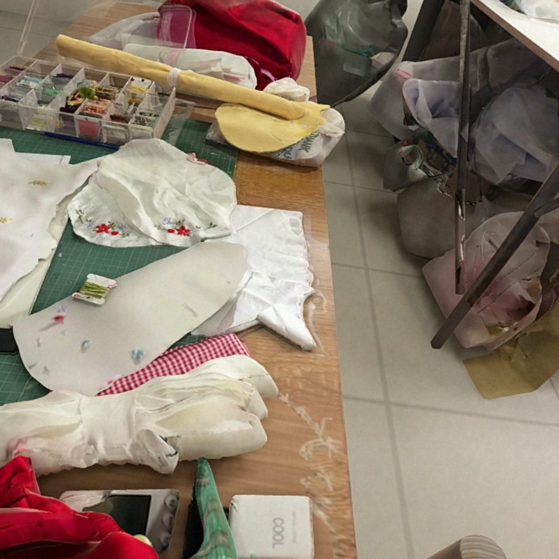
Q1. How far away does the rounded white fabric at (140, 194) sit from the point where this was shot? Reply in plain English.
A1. The distance from the camera to the rounded white fabric at (140, 194) is 630 mm.

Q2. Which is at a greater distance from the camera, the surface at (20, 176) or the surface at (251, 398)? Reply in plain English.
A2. Checking the surface at (20, 176) against the surface at (251, 398), the farther from the camera turns out to be the surface at (20, 176).

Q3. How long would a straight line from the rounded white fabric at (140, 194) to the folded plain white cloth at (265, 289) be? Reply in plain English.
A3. Measured in 3D, the distance from the rounded white fabric at (140, 194) to the folded plain white cloth at (265, 289) is 244 mm.

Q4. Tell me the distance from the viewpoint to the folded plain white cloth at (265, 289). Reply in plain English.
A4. The folded plain white cloth at (265, 289) is at a depth of 546 mm.

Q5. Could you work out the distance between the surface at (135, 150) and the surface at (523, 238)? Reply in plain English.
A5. The distance of the surface at (135, 150) from the surface at (523, 238) is about 1002 mm.

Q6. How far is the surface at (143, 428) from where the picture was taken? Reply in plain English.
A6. Measured from the camera, the surface at (143, 428) is 350 mm away.

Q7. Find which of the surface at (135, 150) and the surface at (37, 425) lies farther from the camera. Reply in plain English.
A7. Between the surface at (135, 150) and the surface at (37, 425), the more distant from the lens is the surface at (135, 150).

